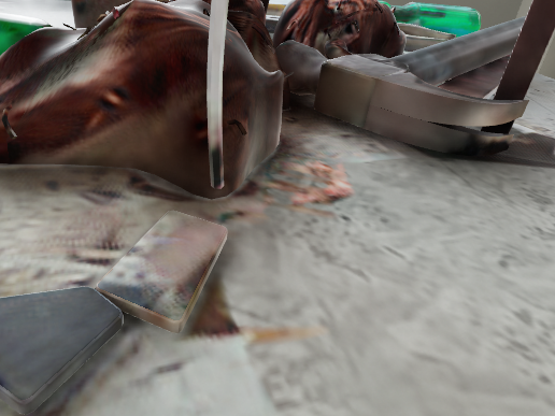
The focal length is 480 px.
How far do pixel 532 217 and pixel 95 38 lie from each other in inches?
5.36

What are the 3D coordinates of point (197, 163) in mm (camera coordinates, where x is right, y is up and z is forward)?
(-21, 12, 125)

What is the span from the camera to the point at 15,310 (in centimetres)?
8.1

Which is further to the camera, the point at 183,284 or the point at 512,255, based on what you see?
the point at 512,255

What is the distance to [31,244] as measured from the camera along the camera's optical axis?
0.10 metres

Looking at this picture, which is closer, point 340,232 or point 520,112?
point 340,232

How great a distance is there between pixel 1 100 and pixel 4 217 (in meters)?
0.04

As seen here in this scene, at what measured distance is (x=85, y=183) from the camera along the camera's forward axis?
127 mm

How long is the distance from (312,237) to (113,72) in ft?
0.23

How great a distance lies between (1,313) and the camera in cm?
8.0

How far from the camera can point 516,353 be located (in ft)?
0.32

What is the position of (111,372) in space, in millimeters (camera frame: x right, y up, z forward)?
(-27, -27, 78)

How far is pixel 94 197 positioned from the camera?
0.399 ft

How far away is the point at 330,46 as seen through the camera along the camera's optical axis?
238 mm

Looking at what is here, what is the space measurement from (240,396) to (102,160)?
84 mm

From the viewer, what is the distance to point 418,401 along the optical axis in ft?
0.28

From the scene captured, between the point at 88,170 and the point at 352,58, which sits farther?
the point at 352,58
